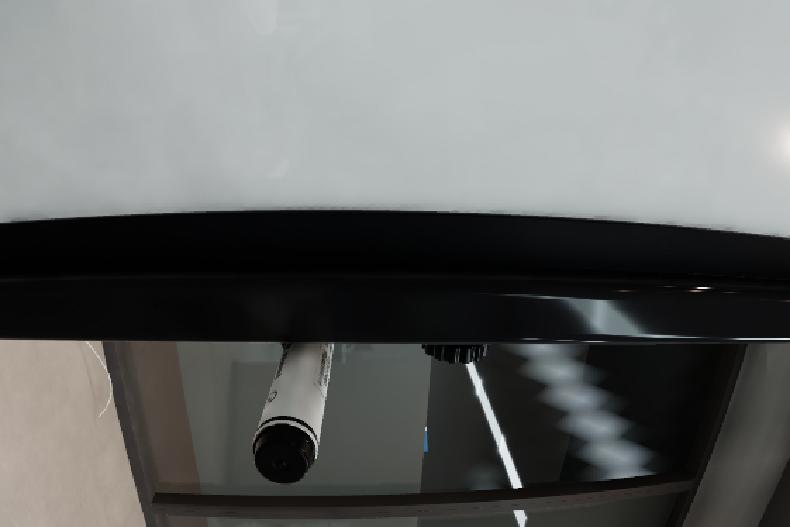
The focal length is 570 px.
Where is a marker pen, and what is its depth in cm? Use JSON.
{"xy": [279, 444], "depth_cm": 12.7}
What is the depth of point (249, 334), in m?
0.166
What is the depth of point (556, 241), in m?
0.166
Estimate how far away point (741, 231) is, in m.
0.164
